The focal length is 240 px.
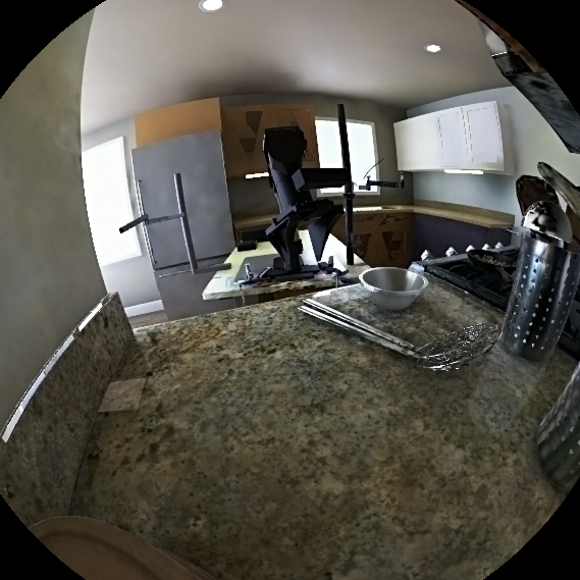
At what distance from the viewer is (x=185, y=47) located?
951mm

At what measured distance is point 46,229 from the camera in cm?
20.0

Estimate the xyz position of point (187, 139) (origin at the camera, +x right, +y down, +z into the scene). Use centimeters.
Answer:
(-80.1, -119.7, 149.9)

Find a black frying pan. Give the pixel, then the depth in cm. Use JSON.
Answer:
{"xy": [506, 275], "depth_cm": 37.4}

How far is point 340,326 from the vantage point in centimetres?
38.0

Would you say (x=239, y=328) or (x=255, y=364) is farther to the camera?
(x=239, y=328)

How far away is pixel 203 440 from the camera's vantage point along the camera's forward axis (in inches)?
8.24

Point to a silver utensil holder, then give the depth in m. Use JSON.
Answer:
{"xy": [530, 285], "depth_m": 0.216}

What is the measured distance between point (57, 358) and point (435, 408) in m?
0.459

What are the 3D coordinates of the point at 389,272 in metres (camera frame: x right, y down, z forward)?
(0.221, -0.039, 0.495)

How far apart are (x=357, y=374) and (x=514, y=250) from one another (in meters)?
0.995

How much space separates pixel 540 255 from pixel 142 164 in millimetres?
2191

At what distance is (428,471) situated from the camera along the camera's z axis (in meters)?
0.148

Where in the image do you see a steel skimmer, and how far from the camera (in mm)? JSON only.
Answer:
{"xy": [324, 317], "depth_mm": 409}

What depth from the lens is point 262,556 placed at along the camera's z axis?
0.322ft

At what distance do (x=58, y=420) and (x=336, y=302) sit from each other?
19.95 inches

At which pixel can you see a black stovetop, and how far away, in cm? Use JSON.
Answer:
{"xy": [449, 275], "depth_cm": 51.1}

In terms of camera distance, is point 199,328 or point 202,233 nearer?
point 199,328

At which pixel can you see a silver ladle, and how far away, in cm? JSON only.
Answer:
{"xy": [543, 221], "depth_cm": 12.1}

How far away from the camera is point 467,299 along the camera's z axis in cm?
43.0

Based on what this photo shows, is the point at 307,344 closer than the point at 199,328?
Yes

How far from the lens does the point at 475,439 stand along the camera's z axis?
0.160 meters

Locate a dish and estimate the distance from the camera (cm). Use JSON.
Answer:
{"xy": [408, 299], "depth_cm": 39.6}
